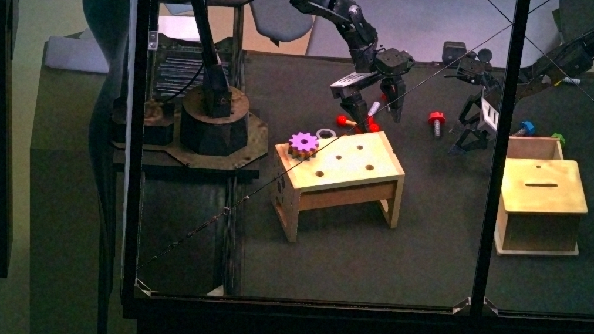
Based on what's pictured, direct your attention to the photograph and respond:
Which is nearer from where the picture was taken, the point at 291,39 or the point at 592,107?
the point at 592,107

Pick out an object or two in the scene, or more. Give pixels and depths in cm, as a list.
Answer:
- blue screw [527,130]: 451.3 cm
- red screw [434,120]: 451.8 cm
- purple gear [301,148]: 420.3 cm
- wooden toy [337,175]: 419.6 cm

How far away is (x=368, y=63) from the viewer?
427.5 centimetres

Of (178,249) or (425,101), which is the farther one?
(425,101)

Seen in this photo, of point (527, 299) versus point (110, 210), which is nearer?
point (527, 299)

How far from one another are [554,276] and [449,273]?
18.9cm

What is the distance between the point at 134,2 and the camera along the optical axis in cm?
376.0

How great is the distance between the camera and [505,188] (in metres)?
4.23

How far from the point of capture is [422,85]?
4.63m

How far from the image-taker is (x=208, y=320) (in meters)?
4.10

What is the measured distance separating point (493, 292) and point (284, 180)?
0.42 m

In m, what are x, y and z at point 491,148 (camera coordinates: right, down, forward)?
(0.371, -0.035, 4.495)

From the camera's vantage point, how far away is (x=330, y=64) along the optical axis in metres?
4.67

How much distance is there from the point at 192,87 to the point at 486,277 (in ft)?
2.71

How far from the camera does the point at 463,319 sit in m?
4.11

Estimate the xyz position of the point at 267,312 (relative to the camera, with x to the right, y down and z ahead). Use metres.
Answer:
(-0.052, 0.253, 4.091)

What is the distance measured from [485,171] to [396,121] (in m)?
0.21

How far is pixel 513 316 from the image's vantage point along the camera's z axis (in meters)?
4.10
